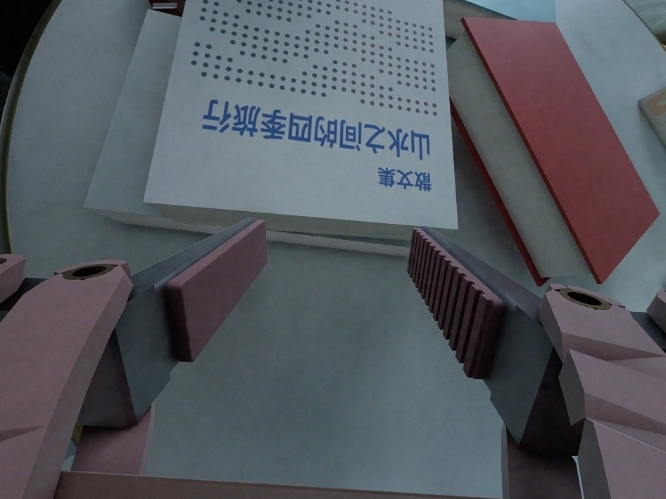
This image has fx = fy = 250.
To center the red book @ (544, 195) on the tool axis, the gripper moves 6.0 inches right and 0.4 inches up.
Measured left/right from the fingertips, pixel (580, 162) sits 7.6 inches right.
Along the tool axis, the red book @ (544, 195) sits beyond the tool tip by 3.4 inches.
The end effector points straight at pixel (391, 183) after shifting 1.2 inches right and 0.9 inches up.
